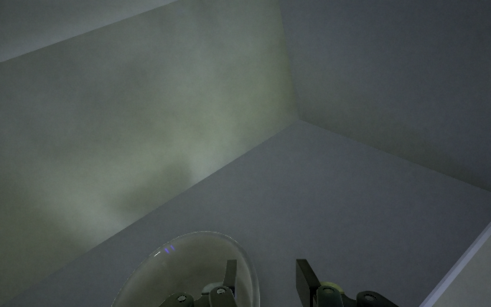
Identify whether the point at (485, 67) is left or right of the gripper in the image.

The lateral correction needed for the point at (485, 67) is to the right.

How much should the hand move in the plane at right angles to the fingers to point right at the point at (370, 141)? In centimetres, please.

The alignment correction needed for the point at (370, 141) in the gripper frame is 17.1 cm right and 10.6 cm up.

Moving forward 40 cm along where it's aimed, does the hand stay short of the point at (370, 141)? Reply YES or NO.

NO

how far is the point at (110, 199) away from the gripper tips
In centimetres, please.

Measured at the fingertips, my distance to the point at (110, 199) is 26.9 cm.

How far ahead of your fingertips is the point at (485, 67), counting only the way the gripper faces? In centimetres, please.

In the gripper's forward direction, the gap from the tips to the point at (485, 67) measures 2.8 cm.

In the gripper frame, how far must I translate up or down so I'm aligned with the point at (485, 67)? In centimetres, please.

Viewed through the wrist-mounted camera, the point at (485, 67) is displaced vertically from the gripper's boresight by 15.9 cm up.

